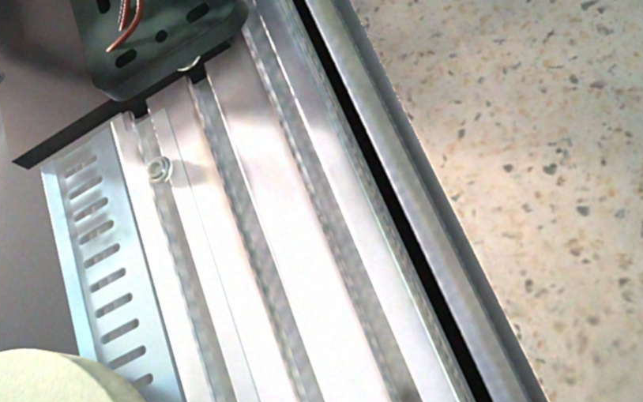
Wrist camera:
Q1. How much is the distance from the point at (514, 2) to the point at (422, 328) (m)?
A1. 0.116 m

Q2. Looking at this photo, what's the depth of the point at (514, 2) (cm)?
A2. 24.7 cm

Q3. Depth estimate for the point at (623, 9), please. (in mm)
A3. 232 mm

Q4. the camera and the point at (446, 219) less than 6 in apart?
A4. No

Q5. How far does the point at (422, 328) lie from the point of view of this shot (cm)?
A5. 22.4 cm

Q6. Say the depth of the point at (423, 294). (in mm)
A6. 248 mm

